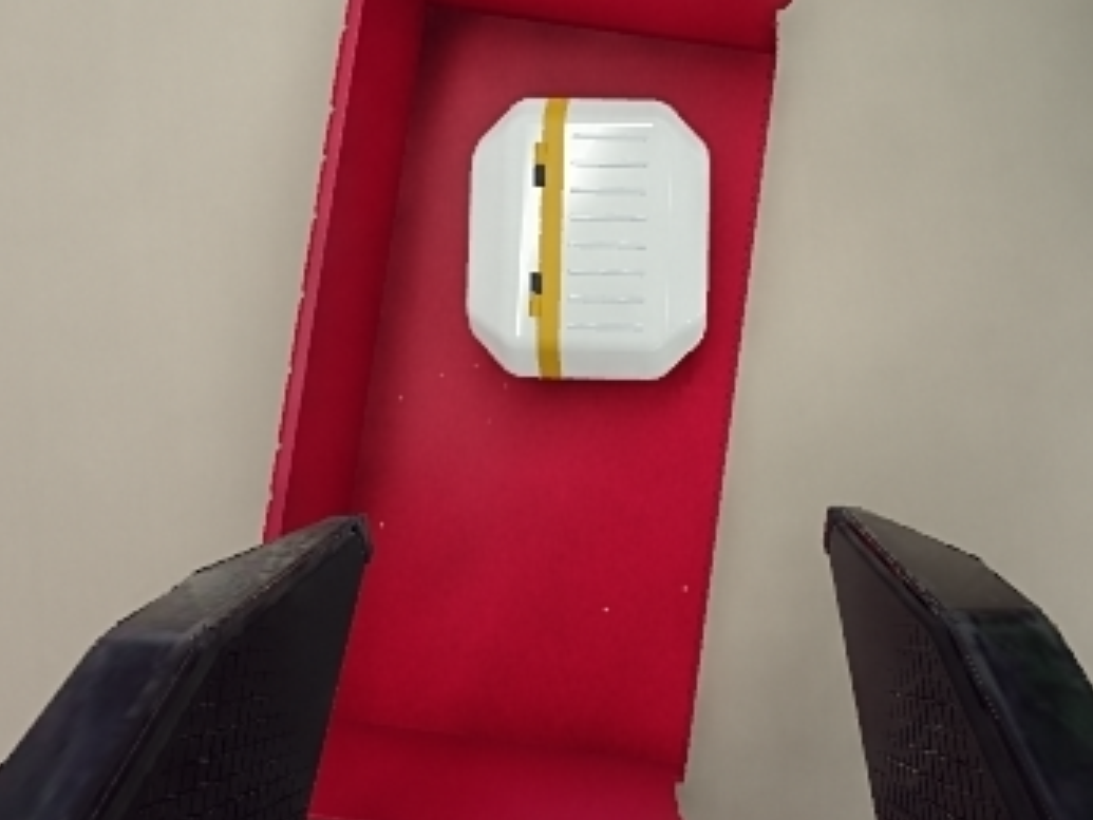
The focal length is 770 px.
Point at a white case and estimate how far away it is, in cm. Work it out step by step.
Position in the image: (546, 277)
Edge pixels: (584, 376), (593, 98)
Size in pixels = √((593 - 584)² + (376 - 98)²) = 278 px
True size ≈ 5.0 cm
Depth = focal length · true size / size in pixels = 770 · 5.0 / 278 = 13.8 cm
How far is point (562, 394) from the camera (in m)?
0.153
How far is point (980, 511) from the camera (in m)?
0.156
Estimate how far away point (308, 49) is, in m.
0.158
